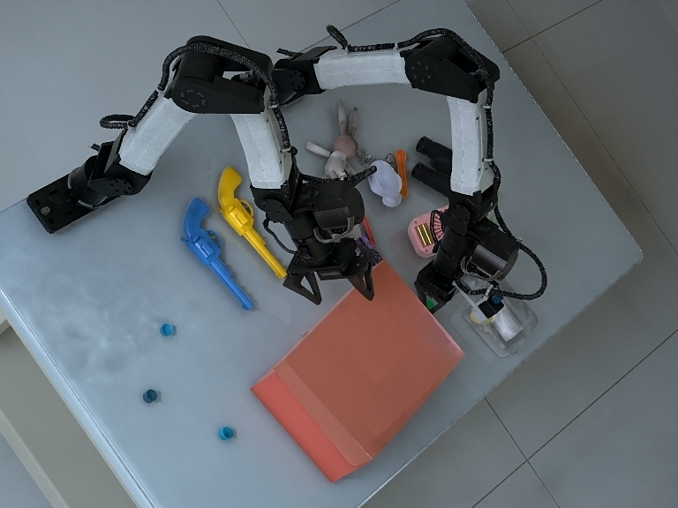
The image puts the black binoculars @ column 438, row 159 at a depth of 10 ft.
The image puts the yellow toy gun @ column 245, row 228 at a depth of 9 ft.
The image puts point column 139, row 425 at a depth of 8 ft.
The image puts the red cardboard box @ column 357, row 357 at a depth of 8 ft.
